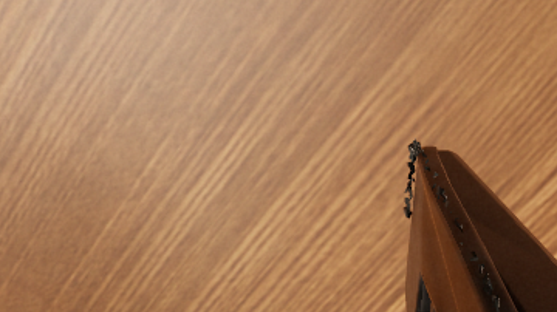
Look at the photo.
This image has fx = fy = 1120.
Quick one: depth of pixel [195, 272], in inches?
Approximately 12.2 inches
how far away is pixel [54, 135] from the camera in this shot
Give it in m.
Approximately 0.284 meters
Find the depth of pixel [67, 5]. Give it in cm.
Approximately 26.0 centimeters
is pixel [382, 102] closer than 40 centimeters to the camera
Yes
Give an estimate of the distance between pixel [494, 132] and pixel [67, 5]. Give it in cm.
Approximately 10.7 centimeters
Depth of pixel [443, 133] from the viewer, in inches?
Approximately 10.8 inches
